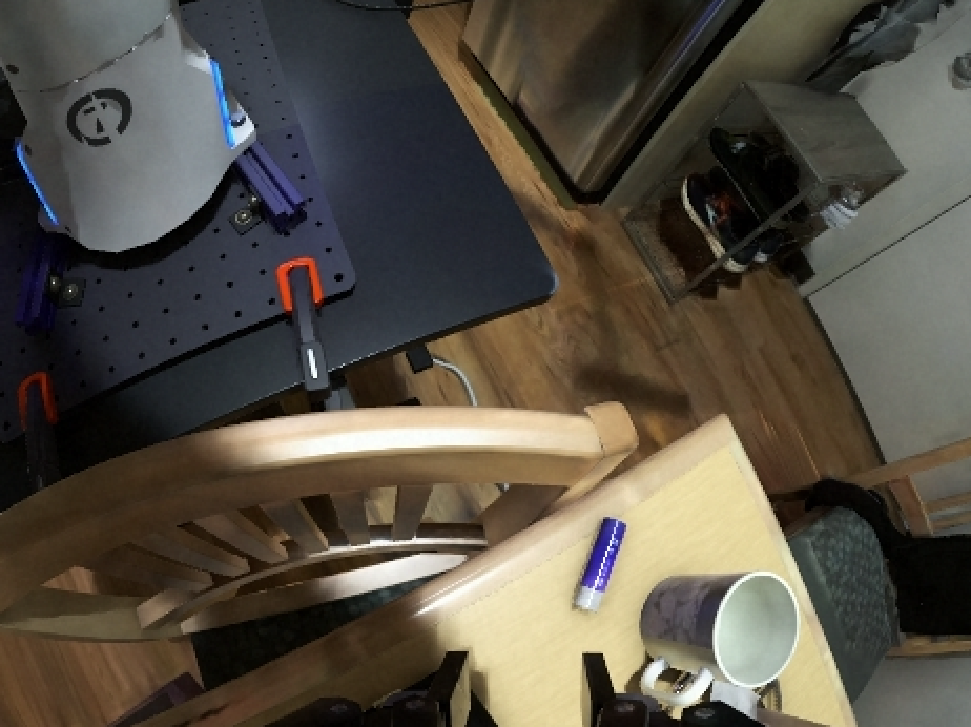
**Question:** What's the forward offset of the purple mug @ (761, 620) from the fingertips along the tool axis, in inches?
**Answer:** Roughly 7.1 inches.

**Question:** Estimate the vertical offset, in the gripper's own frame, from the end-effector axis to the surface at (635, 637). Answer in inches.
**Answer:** For the arm to point straight at the surface at (635, 637), its up/down shift in the gripper's frame is 2.6 inches down.

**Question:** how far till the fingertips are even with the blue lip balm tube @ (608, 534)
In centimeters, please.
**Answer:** About 19.9 centimeters.

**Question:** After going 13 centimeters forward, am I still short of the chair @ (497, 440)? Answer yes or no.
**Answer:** No.

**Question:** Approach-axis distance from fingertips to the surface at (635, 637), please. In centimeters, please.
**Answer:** It's 20.8 centimeters.

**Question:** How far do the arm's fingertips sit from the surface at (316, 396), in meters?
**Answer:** Looks like 0.217 meters.

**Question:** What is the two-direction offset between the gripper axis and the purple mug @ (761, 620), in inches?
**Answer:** Move the gripper 6.6 inches right and 2.0 inches down.

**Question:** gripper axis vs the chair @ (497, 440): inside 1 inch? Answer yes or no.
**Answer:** No.

